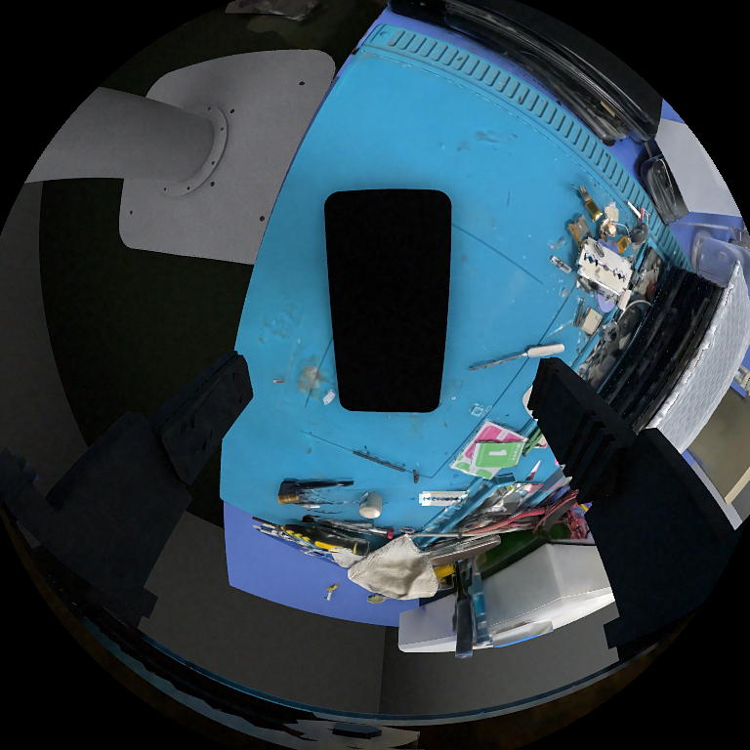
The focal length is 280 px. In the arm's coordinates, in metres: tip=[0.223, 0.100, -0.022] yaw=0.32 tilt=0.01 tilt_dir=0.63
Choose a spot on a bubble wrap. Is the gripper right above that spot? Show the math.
Bubble wrap: at (677, 426)
Where the gripper would land: (394, 307)
Offset right in the picture ≈ 0.179 m
Offset up in the picture ≈ -0.039 m
Picture right, in the arm's axes = (cos(yaw), sin(yaw)) = (cos(0.32), sin(0.32)) = (0.949, 0.315)
Picture up, in the arm's axes = (-sin(yaw), cos(yaw)) = (-0.315, 0.949)
Move = offset right * picture right + offset up * picture up = 0.179 * (0.949, 0.315) + (-0.039) * (-0.315, 0.949) = (0.182, 0.019) m
Goal = tip + move = (0.223, 0.100) + (0.182, 0.019) = (0.405, 0.119) m
Distance to move = sqrt(0.182^2 + 0.019^2) = 0.183 m
Lined up (within 0.02 m)? 0.183 >= 0.02, so no
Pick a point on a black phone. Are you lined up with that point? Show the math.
Black phone: at (384, 249)
Where the gripper would land: (394, 307)
Offset right in the picture ≈ -0.005 m
Offset up in the picture ≈ 0.029 m
Picture right, in the arm's axes = (cos(yaw), sin(yaw)) = (cos(0.32), sin(0.32)) = (0.949, 0.315)
Picture up, in the arm's axes = (-sin(yaw), cos(yaw)) = (-0.315, 0.949)
Move = offset right * picture right + offset up * picture up = -0.005 * (0.949, 0.315) + 0.029 * (-0.315, 0.949) = (-0.014, 0.026) m
Goal = tip + move = (0.223, 0.100) + (-0.014, 0.026) = (0.209, 0.126) m
Distance to move = sqrt((-0.014)^2 + 0.026^2) = 0.030 m
Lined up (within 0.02 m)? 0.030 >= 0.02, so no
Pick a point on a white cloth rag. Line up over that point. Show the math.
White cloth rag: at (372, 573)
Where the gripper would land: (394, 307)
Offset right in the picture ≈ -0.015 m
Offset up in the picture ≈ -0.252 m
Picture right, in the arm's axes = (cos(yaw), sin(yaw)) = (cos(0.32), sin(0.32)) = (0.949, 0.315)
Picture up, in the arm's axes = (-sin(yaw), cos(yaw)) = (-0.315, 0.949)
Move = offset right * picture right + offset up * picture up = -0.015 * (0.949, 0.315) + (-0.252) * (-0.315, 0.949) = (0.065, -0.244) m
Goal = tip + move = (0.223, 0.100) + (0.065, -0.244) = (0.288, -0.144) m
Distance to move = sqrt(0.065^2 + (-0.244)^2) = 0.253 m
Lined up before the move (within 0.02 m)? 0.253 >= 0.02, so no
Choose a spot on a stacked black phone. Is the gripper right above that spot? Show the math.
Stacked black phone: at (630, 413)
Where the gripper would land: (394, 307)
Offset right in the picture ≈ 0.151 m
Offset up in the picture ≈ -0.045 m
Picture right, in the arm's axes = (cos(yaw), sin(yaw)) = (cos(0.32), sin(0.32)) = (0.949, 0.315)
Picture up, in the arm's axes = (-sin(yaw), cos(yaw)) = (-0.315, 0.949)
Move = offset right * picture right + offset up * picture up = 0.151 * (0.949, 0.315) + (-0.045) * (-0.315, 0.949) = (0.157, 0.005) m
Goal = tip + move = (0.223, 0.100) + (0.157, 0.005) = (0.380, 0.105) m
Distance to move = sqrt(0.157^2 + 0.005^2) = 0.157 m
Lined up (within 0.02 m)? 0.157 >= 0.02, so no
